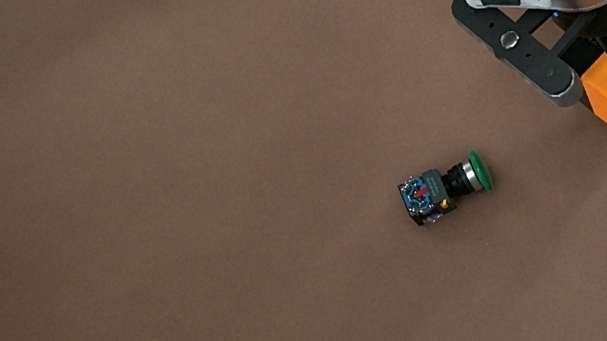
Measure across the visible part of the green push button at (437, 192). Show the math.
Physical size: about 8.0 cm
Opposite edges: (405, 206), (488, 170)
Size in the image = sqrt((488 - 405)^2 + (206 - 170)^2) = 90 px
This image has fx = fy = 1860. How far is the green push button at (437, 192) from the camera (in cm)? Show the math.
Depth = focal length * physical size / size in the image = 1860 * 8.0 / 90 = 165.3 cm
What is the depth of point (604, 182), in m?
1.65
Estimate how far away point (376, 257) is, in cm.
166.8
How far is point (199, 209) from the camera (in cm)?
173.1
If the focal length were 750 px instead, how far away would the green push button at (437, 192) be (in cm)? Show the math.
Depth = focal length * physical size / size in the image = 750 * 8.0 / 90 = 66.7 cm
